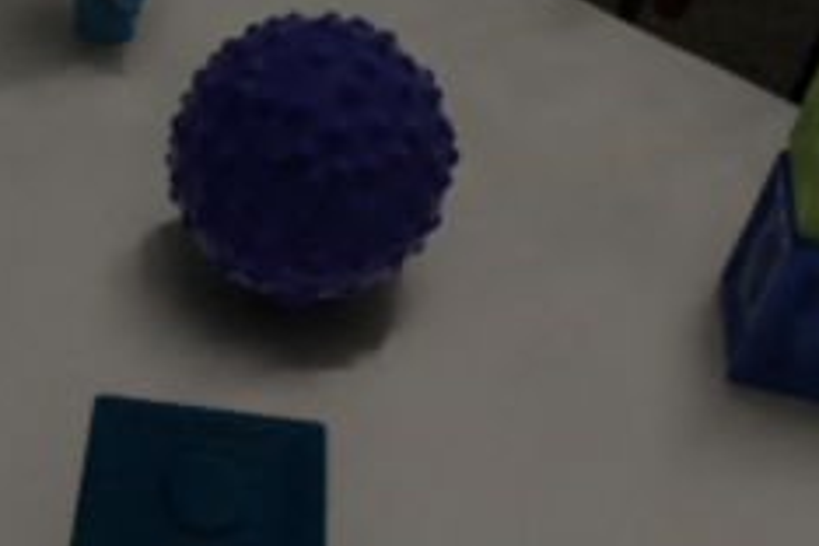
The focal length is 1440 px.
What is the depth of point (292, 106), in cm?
38.9
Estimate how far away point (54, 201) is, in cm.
47.3
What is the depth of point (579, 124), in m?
0.546
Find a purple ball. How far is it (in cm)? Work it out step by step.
Location: (295, 148)
Edge pixels: (179, 221), (440, 91)
Size in pixels = sqrt((440 - 179)^2 + (221 - 91)^2) = 292 px
Physical size ≈ 8.4 cm
Distance = focal length * physical size / size in pixels = 1440 * 8.4 / 292 = 41.4 cm
